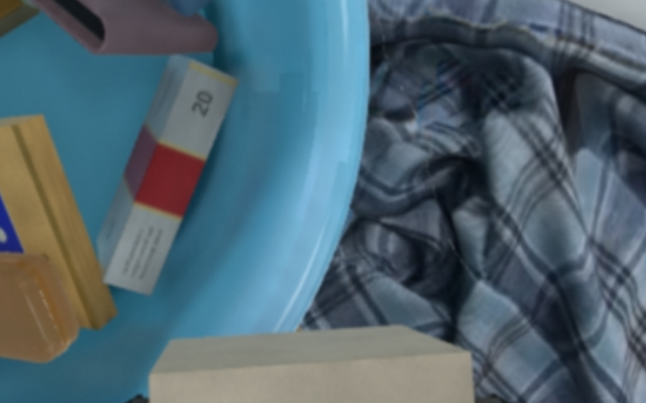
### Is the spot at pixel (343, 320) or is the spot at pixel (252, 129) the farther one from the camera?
The spot at pixel (343, 320)

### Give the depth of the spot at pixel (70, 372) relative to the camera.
About 25.0 cm

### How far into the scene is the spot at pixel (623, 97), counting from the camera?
About 29.8 cm

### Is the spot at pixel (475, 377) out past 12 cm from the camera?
Yes

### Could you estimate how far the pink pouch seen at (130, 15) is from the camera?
About 23.4 cm

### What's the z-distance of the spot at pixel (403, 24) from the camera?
About 28.4 cm

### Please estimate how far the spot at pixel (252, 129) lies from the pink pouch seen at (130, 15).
About 5.9 cm

